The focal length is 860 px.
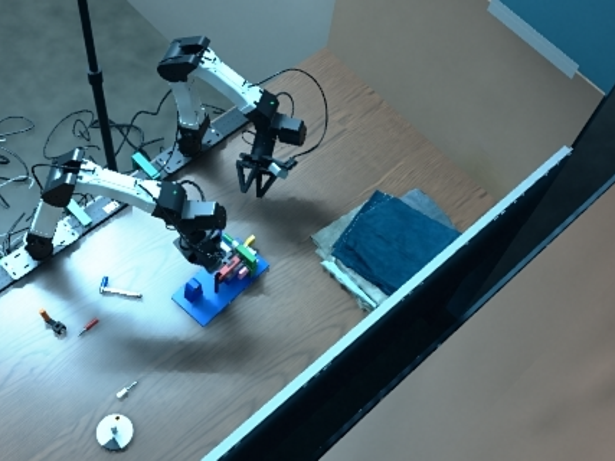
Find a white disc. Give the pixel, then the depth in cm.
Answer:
[115,434], 207.1 cm

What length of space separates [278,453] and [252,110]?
4.063 feet

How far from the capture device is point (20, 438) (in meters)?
2.05

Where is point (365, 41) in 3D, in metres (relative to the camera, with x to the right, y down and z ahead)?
(0.171, -0.563, 2.558)

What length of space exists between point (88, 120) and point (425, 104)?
1.49 metres

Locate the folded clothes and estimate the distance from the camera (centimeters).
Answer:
(344, 275), 231.3 centimeters

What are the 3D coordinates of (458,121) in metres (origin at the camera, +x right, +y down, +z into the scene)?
(0.430, -0.309, 2.444)

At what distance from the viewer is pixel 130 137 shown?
3373 mm

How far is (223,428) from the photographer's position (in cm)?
211.6

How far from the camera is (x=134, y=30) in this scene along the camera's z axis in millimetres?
3631

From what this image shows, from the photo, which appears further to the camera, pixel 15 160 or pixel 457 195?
pixel 15 160

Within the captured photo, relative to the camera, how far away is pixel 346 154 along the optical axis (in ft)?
8.36

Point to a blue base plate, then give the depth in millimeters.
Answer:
(205, 293), 2272 millimeters

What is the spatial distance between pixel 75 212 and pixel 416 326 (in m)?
1.35

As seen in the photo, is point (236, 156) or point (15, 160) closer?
point (236, 156)

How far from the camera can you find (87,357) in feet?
7.10

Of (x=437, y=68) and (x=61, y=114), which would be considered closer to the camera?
(x=437, y=68)

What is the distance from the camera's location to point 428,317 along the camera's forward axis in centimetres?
309.4

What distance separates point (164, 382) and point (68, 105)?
1.64m

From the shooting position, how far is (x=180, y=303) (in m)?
2.25
